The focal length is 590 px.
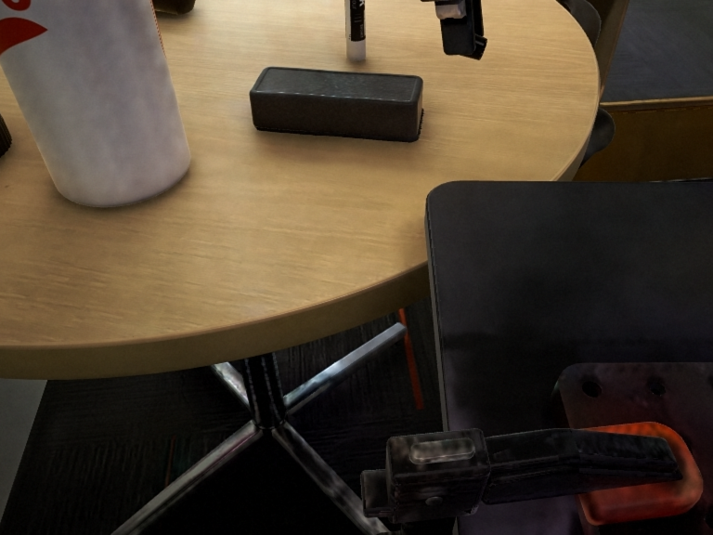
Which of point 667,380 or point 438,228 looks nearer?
point 667,380

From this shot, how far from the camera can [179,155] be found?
0.397m

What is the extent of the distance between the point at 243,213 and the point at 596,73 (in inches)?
13.24

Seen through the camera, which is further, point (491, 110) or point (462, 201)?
point (491, 110)

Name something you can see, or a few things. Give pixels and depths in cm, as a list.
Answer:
- black whiteboard eraser [365, 112]: 42.7 cm
- white marker [352, 6]: 50.1 cm
- white flask [97, 114]: 34.1 cm

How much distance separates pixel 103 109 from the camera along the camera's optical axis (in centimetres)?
34.0

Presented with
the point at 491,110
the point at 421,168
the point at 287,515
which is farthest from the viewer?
the point at 287,515

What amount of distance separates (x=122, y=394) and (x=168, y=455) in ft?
0.539

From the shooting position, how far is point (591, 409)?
0.716ft

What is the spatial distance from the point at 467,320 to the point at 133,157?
23.0 centimetres

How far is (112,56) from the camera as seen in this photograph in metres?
0.326

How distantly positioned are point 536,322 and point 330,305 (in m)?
0.112

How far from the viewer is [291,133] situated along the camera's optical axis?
1.468 ft

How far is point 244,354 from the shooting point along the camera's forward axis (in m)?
0.329

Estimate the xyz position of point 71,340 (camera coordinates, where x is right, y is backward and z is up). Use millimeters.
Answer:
(-146, -307, -37)

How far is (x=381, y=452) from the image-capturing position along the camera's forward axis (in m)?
0.979

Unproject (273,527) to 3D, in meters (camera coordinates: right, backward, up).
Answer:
(-0.125, -0.897, -0.391)

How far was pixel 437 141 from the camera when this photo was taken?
17.15 inches
